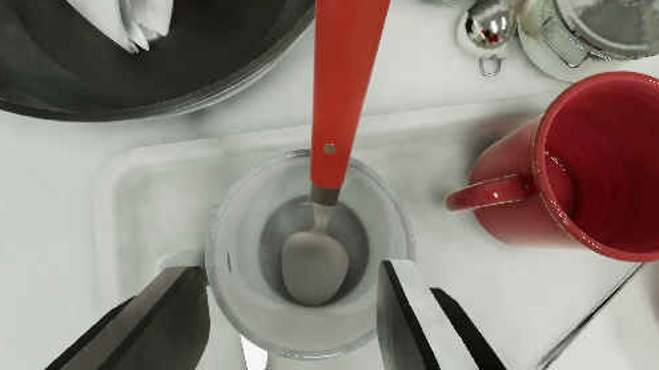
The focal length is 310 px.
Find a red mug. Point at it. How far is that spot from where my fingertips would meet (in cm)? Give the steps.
Where the fingertips would meet: pixel (291, 292), depth ≈ 7.6 cm
Red mug: pixel (639, 131), depth ≈ 17.1 cm
Ahead = object depth - fingertip depth = 17.1 - 7.6 = 9.5 cm
Right of the fingertips ≈ 18.2 cm
Down from the fingertips ≈ -6.3 cm
Straight-line distance = √(ahead² + right² + down²) = √(9.5² + 18.2² + (-6.3)²) = 21.5 cm
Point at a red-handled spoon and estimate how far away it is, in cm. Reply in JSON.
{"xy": [350, 19], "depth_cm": 7.1}
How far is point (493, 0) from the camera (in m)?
0.221
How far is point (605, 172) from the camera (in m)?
0.199
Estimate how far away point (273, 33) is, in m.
0.235
